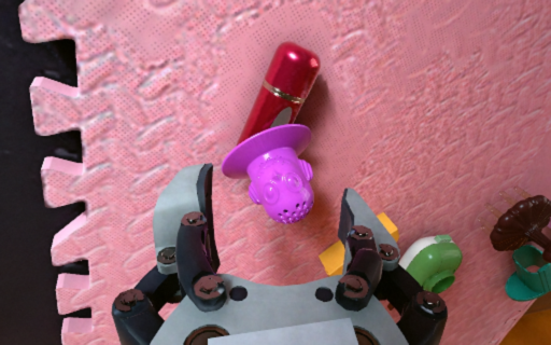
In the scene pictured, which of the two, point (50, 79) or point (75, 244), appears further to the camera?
point (75, 244)

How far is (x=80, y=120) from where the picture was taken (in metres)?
0.189

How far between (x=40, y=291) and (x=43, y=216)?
7.0 cm

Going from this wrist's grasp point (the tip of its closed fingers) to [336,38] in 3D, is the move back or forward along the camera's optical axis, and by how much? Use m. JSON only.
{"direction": "forward", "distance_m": 0.020}

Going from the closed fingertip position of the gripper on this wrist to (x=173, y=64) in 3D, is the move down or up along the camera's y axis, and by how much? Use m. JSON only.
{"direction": "up", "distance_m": 0.066}

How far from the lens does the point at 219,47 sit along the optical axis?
191 millimetres

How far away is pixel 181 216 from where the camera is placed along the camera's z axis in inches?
5.44

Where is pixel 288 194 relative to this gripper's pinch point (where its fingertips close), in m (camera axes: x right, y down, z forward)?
(0.006, 0.001, 0.005)

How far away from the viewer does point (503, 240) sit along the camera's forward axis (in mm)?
339

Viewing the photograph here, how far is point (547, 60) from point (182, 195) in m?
0.289

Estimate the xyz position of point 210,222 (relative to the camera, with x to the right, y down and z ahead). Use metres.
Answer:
(-0.030, 0.023, 0.168)

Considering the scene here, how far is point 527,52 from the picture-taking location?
263mm

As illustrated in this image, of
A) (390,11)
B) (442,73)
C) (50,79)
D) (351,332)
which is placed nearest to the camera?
(351,332)

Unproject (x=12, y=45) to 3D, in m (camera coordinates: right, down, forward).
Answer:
(-0.127, -0.061, 0.176)

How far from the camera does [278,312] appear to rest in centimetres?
10.5

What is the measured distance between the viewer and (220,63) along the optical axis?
0.196m

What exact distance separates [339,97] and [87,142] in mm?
150

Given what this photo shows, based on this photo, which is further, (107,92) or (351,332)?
(107,92)

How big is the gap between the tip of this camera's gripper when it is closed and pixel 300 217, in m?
0.022

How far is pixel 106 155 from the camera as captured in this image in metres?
0.205

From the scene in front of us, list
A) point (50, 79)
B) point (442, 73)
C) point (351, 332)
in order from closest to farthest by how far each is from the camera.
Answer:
point (351, 332) → point (50, 79) → point (442, 73)

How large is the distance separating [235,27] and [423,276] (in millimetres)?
266

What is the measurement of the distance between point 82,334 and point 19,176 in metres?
0.135

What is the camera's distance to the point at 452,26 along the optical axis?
23.0 cm

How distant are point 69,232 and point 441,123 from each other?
26.9 cm

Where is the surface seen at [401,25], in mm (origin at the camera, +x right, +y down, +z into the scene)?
(76, -88, 219)

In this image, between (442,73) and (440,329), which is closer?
(440,329)
